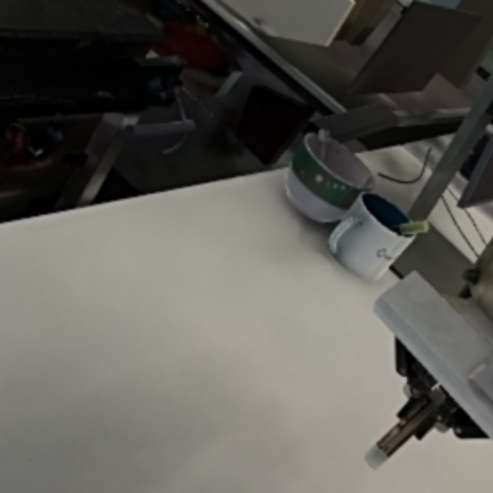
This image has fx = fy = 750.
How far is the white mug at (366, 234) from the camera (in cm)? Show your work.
Real size ≈ 9.8 cm
Edge pixels: (343, 217), (396, 256)
Size in pixels = √((396 - 343)² + (256 - 217)²) = 66 px
Distance from the camera = focal length × real size / size in pixels = 750 × 9.8 / 66 = 111.4 cm
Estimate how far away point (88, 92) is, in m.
1.248
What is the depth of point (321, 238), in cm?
115.5
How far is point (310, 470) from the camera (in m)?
0.742
